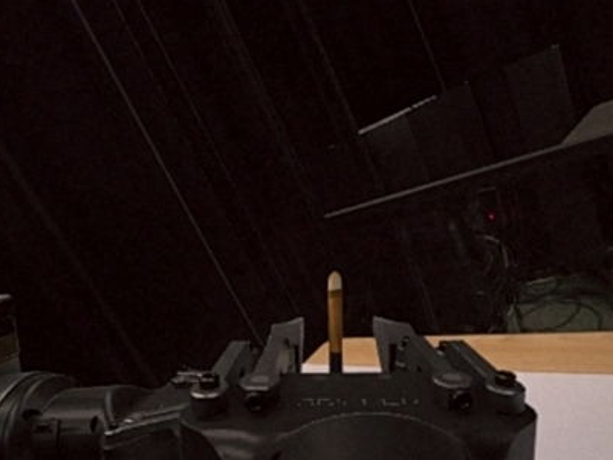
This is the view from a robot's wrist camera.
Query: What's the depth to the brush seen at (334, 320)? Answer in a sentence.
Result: That's 0.24 metres.
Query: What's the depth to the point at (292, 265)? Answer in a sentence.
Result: That's 1.92 metres.
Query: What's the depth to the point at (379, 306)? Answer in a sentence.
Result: That's 1.97 metres.
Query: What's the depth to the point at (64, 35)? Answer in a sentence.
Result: That's 1.48 metres.
